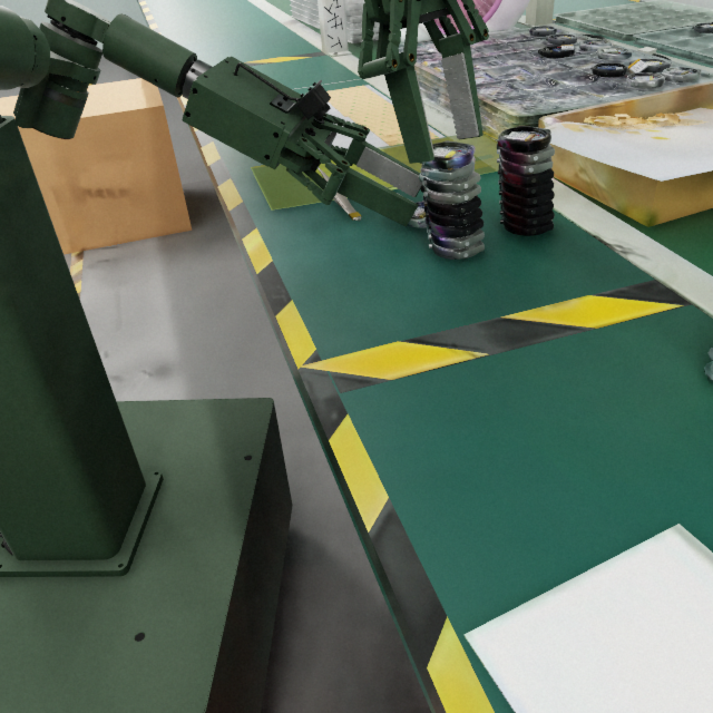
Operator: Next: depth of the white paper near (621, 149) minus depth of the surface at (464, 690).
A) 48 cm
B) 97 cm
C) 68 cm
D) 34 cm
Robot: D) 34 cm
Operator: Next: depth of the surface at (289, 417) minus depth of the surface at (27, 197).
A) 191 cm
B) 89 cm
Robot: B) 89 cm
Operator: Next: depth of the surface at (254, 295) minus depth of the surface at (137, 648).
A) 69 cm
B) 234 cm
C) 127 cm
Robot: C) 127 cm
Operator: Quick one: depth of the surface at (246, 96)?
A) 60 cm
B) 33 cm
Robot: A) 60 cm
